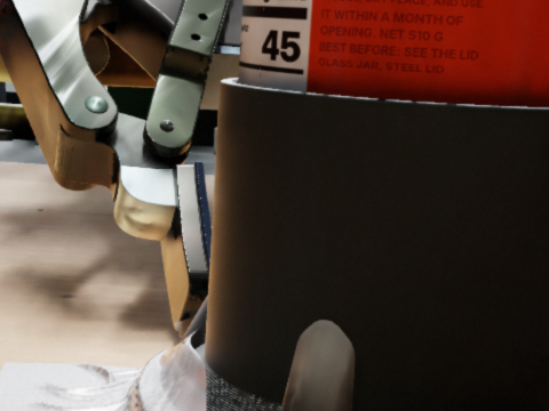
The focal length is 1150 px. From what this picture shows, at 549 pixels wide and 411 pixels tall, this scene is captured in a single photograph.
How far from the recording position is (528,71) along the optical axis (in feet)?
0.646

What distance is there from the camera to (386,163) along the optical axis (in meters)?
0.193

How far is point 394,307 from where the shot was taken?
19.7cm

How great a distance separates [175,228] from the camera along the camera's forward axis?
0.278 meters

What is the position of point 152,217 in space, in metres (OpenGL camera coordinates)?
(-0.030, -0.003, -0.282)

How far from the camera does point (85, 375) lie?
0.822 ft

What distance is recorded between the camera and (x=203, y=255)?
0.269 metres

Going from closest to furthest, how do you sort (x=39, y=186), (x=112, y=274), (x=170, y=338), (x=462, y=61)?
(x=462, y=61) → (x=170, y=338) → (x=112, y=274) → (x=39, y=186)

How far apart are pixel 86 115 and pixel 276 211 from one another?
94 millimetres

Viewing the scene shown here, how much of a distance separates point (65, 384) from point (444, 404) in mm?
86

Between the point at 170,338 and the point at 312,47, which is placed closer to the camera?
the point at 312,47

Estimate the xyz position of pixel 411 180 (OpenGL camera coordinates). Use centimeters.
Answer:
(2.3, 0.4, -19.3)

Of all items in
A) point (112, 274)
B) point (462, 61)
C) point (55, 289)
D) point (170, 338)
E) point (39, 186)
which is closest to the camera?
point (462, 61)

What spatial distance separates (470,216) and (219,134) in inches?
2.15

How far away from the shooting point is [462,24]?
19.3 centimetres

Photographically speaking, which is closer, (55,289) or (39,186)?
(55,289)

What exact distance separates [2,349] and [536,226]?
13.1 centimetres

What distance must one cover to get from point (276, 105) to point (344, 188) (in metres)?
0.020

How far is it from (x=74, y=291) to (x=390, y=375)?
0.149 meters

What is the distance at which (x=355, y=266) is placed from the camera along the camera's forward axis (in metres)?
0.198

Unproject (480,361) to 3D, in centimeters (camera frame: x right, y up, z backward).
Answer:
(3.6, -2.7, -20.0)

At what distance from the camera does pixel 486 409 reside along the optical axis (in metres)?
0.202

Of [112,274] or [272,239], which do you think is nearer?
[272,239]
